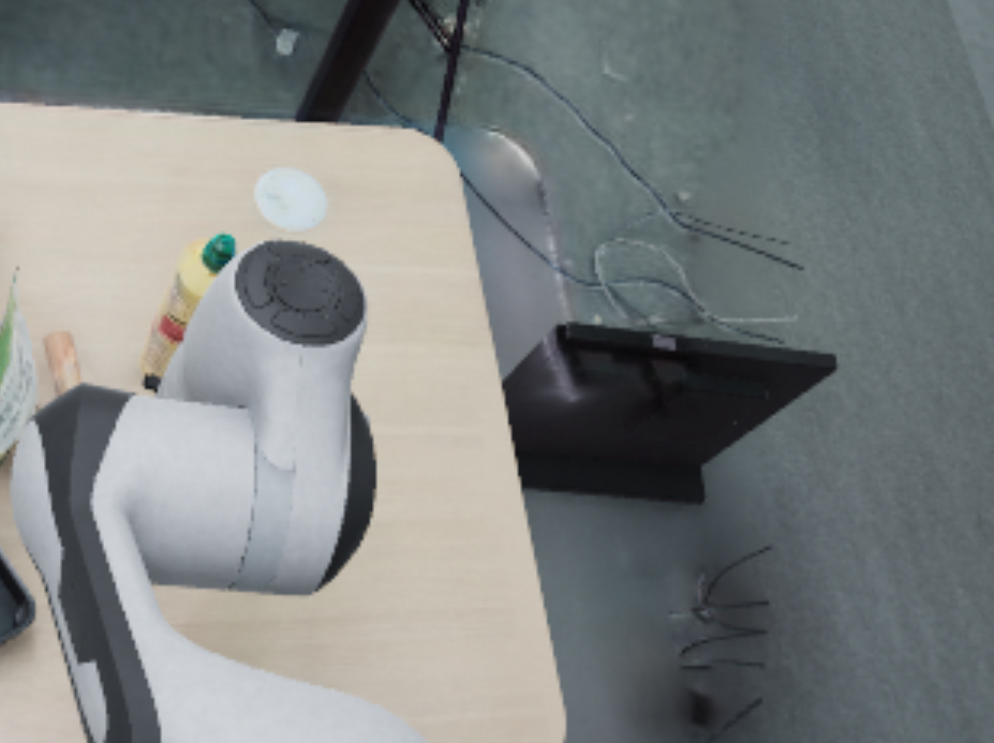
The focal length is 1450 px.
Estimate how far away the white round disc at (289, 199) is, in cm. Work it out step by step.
Real size ≈ 7.4 cm
Opposite edges: (264, 174), (314, 224)
Apparent size = √((314 - 264)² + (224 - 174)²) = 71 px
Depth = focal length × real size / apparent size = 1450 × 7.4 / 71 = 151.1 cm
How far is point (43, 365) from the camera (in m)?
1.338
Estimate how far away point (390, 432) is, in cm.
141.2
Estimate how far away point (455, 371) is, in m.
1.463
